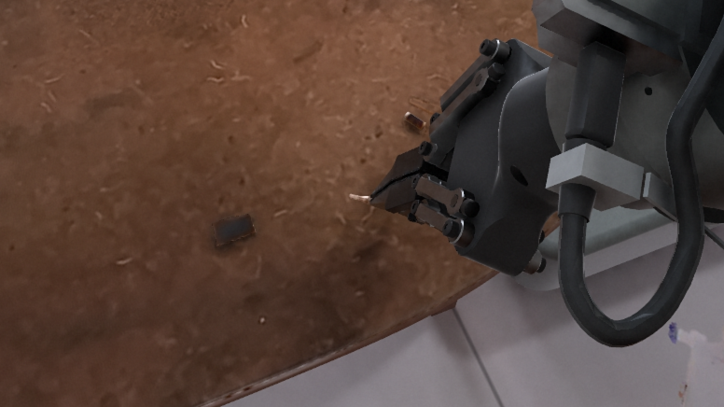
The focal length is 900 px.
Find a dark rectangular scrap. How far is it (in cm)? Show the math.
Position in the image: (240, 229)
Edge pixels: (214, 234), (252, 222)
Apparent size = √((252 - 214)² + (234 - 222)²) = 40 px
Physical size ≈ 2.0 cm
Depth = focal length · physical size / apparent size = 900 · 2.0 / 40 = 45.0 cm
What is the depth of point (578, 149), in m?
0.206
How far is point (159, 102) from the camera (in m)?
0.492
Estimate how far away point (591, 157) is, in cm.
20.3
